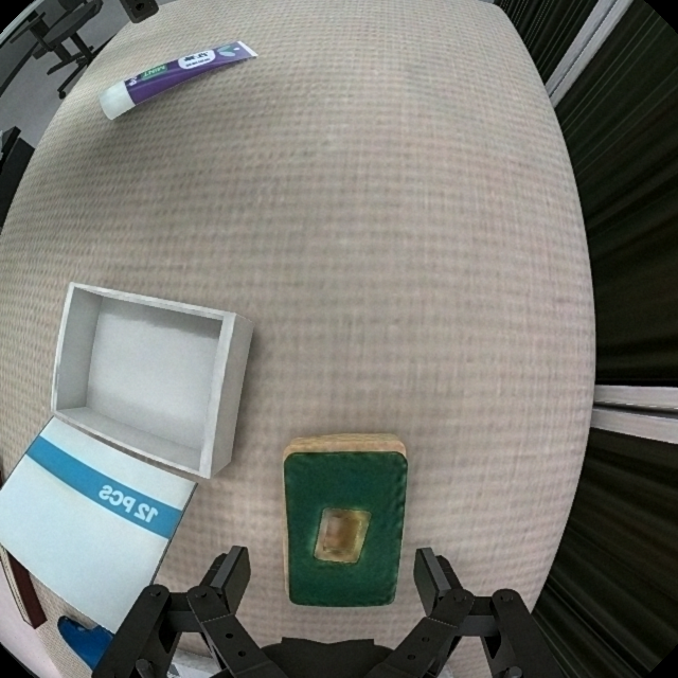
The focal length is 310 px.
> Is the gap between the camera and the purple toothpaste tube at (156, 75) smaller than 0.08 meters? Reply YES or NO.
NO
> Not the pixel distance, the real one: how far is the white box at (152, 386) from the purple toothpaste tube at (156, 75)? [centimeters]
Just about 28.4 centimeters.
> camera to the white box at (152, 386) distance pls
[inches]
7.2 inches from the camera.
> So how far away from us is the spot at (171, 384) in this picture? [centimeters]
Depth: 18.4 centimeters.
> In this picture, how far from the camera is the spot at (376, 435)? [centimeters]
17.4 centimeters or so.
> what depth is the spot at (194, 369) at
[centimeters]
It's 18.4 centimeters away.
